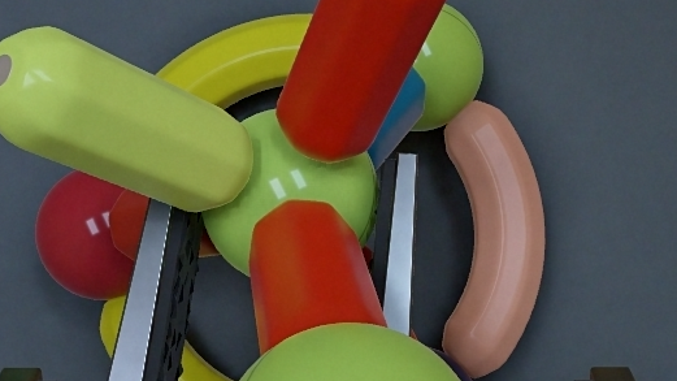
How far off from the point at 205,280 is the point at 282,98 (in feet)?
0.394

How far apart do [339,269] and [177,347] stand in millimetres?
54

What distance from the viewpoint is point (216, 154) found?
7.89 inches

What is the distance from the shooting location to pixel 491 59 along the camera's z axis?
0.323 metres

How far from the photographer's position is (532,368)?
0.310 meters

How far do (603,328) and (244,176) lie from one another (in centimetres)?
13.9

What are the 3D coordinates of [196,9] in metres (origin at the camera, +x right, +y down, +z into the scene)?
(-0.039, -0.050, 0.328)

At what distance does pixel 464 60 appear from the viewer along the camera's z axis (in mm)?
292

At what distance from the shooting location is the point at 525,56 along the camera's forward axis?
0.323 m

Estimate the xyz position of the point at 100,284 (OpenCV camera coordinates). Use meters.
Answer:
(-0.057, 0.022, 0.289)

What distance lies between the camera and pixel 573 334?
311 mm

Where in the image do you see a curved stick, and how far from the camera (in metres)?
[486, 343], 0.287 metres

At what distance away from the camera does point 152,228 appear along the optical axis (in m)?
0.216

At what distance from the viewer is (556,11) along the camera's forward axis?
32.4 cm

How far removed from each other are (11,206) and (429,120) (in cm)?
11.5
